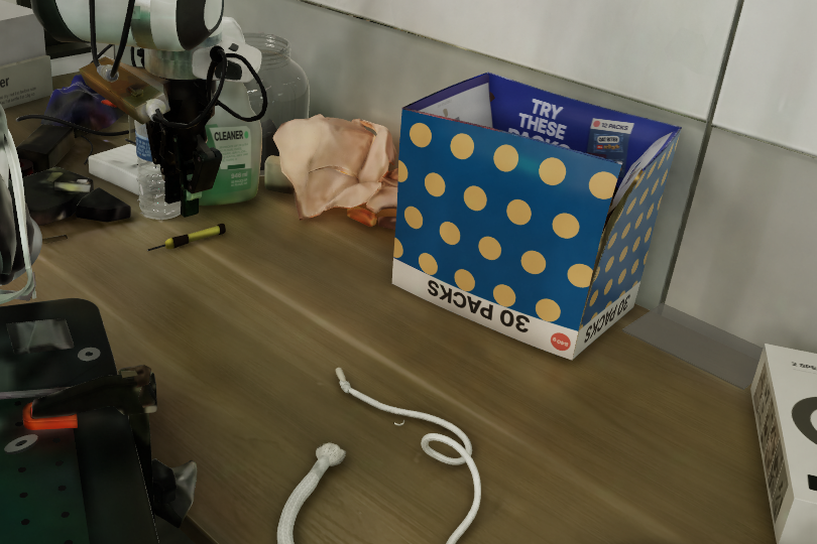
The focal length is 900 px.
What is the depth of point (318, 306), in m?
1.05
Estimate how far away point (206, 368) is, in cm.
93.0
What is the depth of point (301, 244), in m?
1.18
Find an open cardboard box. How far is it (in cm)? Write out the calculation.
Position in the image: (513, 212)
Opposite edges: (398, 178), (648, 249)
Size in pixels = √((648 - 398)² + (249 - 178)²) = 260 px
Real size ≈ 29.1 cm
Distance from the camera = focal length × real size / size in pixels = 900 × 29.1 / 260 = 100.7 cm
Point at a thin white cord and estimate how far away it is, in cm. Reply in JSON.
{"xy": [443, 423], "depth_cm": 85.2}
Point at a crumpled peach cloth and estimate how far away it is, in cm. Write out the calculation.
Position in the image: (312, 162)
Opposite edges: (281, 170), (395, 159)
Size in pixels = √((395 - 281)² + (170 - 159)²) = 115 px
Real size ≈ 16.3 cm
Distance from the camera = focal length × real size / size in pixels = 900 × 16.3 / 115 = 127.6 cm
